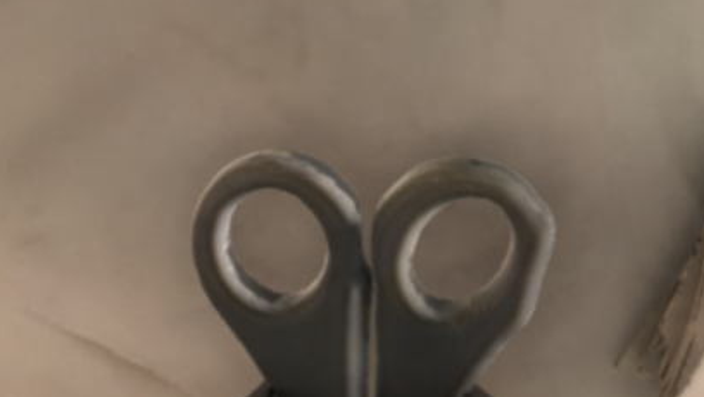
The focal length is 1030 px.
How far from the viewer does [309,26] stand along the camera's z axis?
170 mm

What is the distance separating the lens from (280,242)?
0.189 m

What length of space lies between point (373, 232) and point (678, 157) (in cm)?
6.0

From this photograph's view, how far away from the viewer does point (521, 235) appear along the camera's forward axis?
6.05 inches

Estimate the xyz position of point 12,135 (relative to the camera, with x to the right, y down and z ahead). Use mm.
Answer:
(-59, -11, 180)

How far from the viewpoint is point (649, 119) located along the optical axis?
0.581ft

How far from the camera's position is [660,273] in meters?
0.191

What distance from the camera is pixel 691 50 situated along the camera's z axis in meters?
0.171

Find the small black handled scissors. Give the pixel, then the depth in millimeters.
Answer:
[414,344], 165 millimeters

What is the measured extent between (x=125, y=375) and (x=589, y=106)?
0.103 m

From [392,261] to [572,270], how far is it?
0.049m

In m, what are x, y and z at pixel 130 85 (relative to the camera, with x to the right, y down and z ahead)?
(-0.038, -0.019, 0.175)

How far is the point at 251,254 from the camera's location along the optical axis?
190 mm

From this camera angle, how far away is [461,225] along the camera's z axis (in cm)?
18.7

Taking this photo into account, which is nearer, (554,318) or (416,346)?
(416,346)

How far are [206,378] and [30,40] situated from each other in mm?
74

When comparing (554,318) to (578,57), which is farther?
(554,318)
